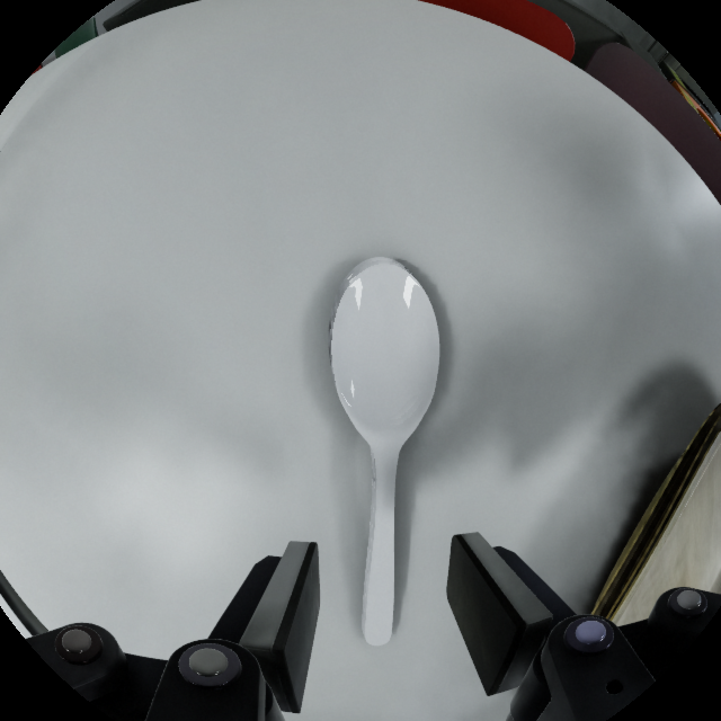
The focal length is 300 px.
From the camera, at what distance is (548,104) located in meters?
0.123

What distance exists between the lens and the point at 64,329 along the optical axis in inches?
4.31

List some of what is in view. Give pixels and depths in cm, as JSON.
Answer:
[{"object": "white plastic spoon", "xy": [367, 329], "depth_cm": 10.8}]

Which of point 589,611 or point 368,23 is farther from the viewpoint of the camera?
point 368,23

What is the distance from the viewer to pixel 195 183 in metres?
0.115

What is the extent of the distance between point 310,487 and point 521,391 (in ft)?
0.297

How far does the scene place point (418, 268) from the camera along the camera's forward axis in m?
0.112

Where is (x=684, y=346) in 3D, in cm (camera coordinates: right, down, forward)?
(20.7, -0.9, 11.1)

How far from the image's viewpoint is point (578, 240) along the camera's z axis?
4.51 inches

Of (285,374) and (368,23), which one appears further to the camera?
(368,23)

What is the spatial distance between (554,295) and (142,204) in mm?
209

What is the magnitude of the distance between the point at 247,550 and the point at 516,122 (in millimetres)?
261

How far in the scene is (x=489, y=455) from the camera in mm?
107

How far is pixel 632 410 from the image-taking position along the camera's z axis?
0.108m

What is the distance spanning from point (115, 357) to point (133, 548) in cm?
9.8

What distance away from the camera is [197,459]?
10.6 centimetres

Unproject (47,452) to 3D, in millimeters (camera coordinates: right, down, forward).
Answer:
(-188, 55, 104)
